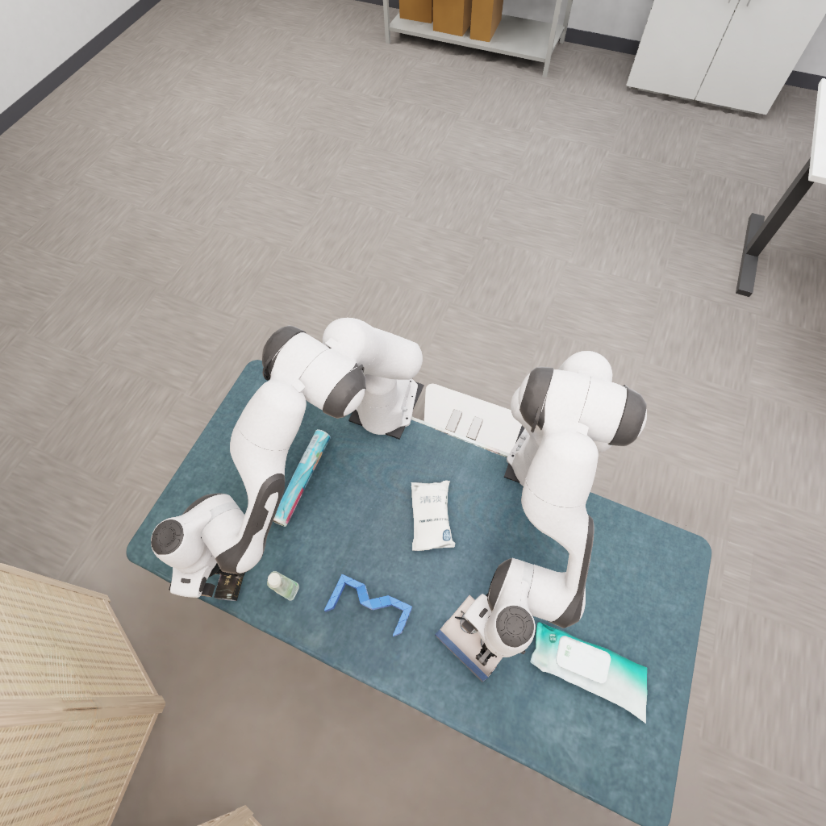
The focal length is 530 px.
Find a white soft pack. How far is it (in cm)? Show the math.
Position in the image: (431, 526)
Endpoints: (430, 483), (433, 548)
Size in the image = √((433 − 430)² + (548 − 483)²) = 65 px
Physical size ≈ 18.4 cm
Distance from the camera = focal length × physical size ÷ size in the image = 530 × 18.4 ÷ 65 = 150.0 cm
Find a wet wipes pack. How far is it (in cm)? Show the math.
Position in the image: (565, 657)
Endpoints: (583, 688), (604, 647)
Size in the image = √((604 − 583)² + (688 − 647)²) = 46 px
Physical size ≈ 11.0 cm
Distance from the camera = focal length × physical size ÷ size in the image = 530 × 11.0 ÷ 46 = 126.7 cm
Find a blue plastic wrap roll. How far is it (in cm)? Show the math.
Position in the image: (317, 451)
Endpoints: (278, 524), (324, 431)
Size in the image = √((324 − 278)² + (524 − 431)²) = 104 px
Physical size ≈ 29.9 cm
Distance from the camera = focal length × physical size ÷ size in the image = 530 × 29.9 ÷ 104 = 152.4 cm
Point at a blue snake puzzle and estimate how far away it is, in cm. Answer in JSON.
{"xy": [373, 602], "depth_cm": 133.2}
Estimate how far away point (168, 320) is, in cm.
278.2
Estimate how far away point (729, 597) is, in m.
2.082
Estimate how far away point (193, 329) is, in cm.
275.1
